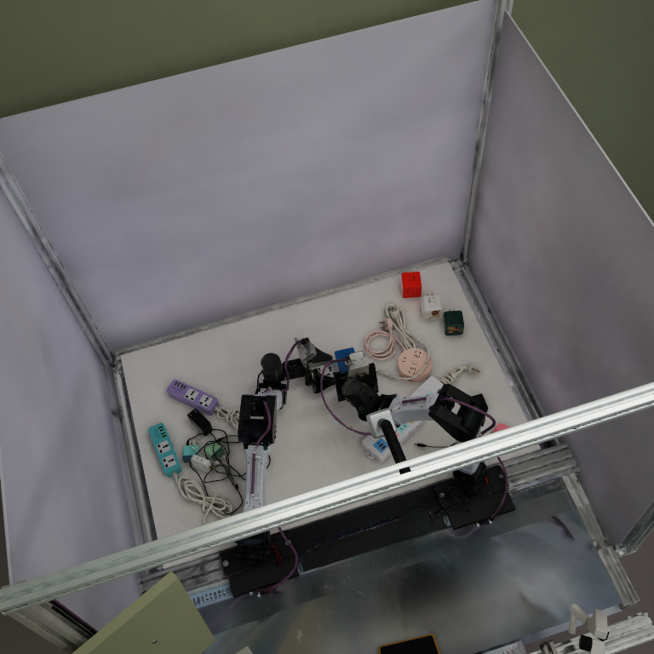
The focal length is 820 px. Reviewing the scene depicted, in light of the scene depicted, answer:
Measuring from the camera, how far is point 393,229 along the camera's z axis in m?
2.558

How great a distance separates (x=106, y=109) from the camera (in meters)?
1.879

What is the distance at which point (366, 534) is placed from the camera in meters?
2.223

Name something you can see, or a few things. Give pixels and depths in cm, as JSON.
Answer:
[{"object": "dark green plug cube", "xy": [456, 319], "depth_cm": 250.9}, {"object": "purple power strip", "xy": [181, 392], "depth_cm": 245.8}, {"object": "red plug adapter", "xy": [407, 279], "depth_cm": 259.8}, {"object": "teal power strip", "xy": [171, 470], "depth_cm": 232.3}, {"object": "pink round socket", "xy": [414, 361], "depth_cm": 247.0}]

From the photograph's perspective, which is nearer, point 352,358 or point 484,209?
point 352,358

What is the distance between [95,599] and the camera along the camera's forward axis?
1.723 metres

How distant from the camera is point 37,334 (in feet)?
6.149

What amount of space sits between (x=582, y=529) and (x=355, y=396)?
0.715 meters

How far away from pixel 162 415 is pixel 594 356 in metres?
1.250

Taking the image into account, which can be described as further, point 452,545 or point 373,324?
point 373,324

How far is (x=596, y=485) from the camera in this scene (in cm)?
220.7

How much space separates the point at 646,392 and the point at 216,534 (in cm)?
70.7

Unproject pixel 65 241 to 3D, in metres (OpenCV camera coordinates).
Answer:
(-0.695, -0.228, 2.181)

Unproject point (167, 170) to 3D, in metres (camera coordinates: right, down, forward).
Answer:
(-0.406, -0.397, 2.085)

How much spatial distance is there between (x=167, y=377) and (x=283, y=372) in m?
0.390

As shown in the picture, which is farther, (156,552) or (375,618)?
(375,618)

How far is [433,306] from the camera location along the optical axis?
2.541 meters

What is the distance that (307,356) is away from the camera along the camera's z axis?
2324 millimetres
